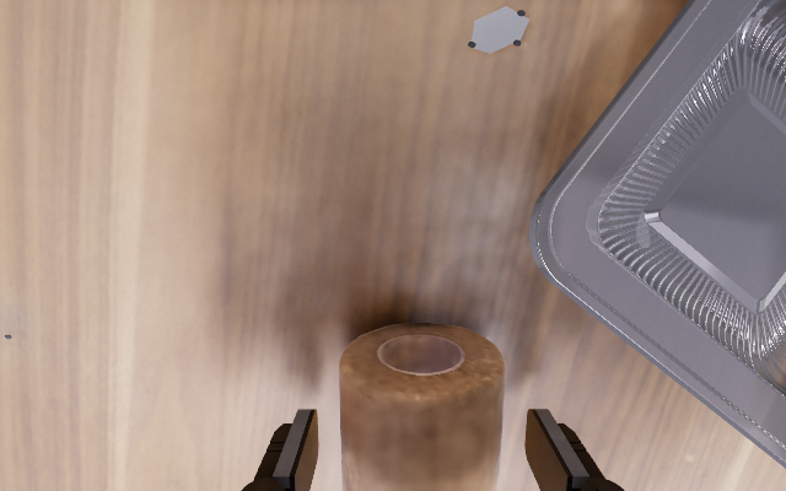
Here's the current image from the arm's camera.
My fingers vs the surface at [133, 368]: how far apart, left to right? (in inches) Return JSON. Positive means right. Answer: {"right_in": -4.9}
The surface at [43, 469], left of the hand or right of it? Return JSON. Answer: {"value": "left"}
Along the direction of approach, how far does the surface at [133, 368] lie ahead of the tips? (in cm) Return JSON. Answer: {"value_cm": 2.0}
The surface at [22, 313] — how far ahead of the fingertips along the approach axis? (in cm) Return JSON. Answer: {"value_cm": 2.0}
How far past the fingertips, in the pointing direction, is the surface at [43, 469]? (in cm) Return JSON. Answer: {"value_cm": 2.0}
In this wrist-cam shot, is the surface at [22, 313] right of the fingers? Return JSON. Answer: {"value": false}
